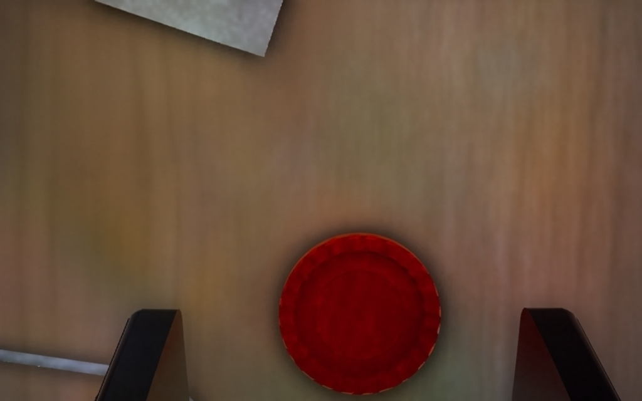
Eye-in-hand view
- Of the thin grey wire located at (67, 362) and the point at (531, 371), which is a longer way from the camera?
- The thin grey wire located at (67, 362).
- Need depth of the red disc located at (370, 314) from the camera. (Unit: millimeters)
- 154 millimeters.
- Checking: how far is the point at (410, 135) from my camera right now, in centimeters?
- 15.5 centimeters.
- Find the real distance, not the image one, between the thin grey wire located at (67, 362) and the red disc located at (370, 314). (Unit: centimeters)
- 6.3 centimeters.
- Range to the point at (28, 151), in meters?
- 0.156 meters.
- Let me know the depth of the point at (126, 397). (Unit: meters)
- 0.097 meters.
